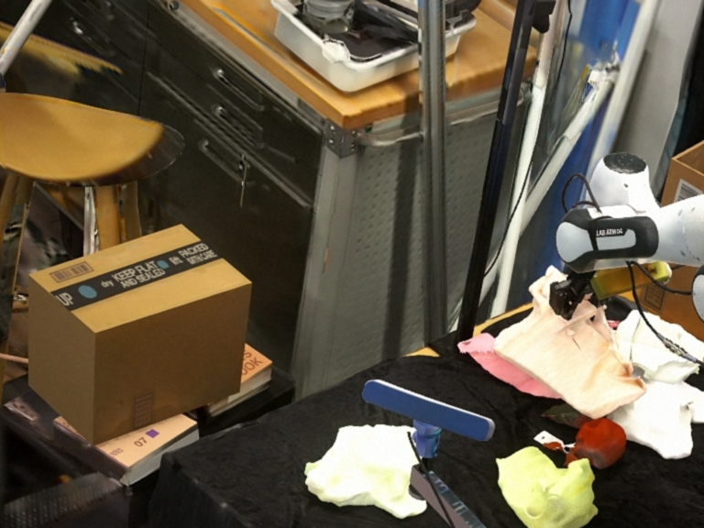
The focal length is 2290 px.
What depth would a depth sensor at the camera report for the point at (623, 260) in m? Round it. Digits only. Answer: 3.6
distance from camera to the pale cloth near (540, 348) in m? Round it. Digits only. Answer: 3.8
I want to know how far the metal rail near (434, 330) is from the camera. (in m) Round it. Digits only. Answer: 4.7
Compare the yellow-green cloth near (533, 502) with the stool near (75, 158): which one is closer to the camera? Answer: yellow-green cloth
Quick one: depth of the point at (117, 372) in m? Round it. Digits only. Answer: 4.1
How far is the point at (115, 361) from where the picture was taken in m? Round it. Digits only. Answer: 4.1
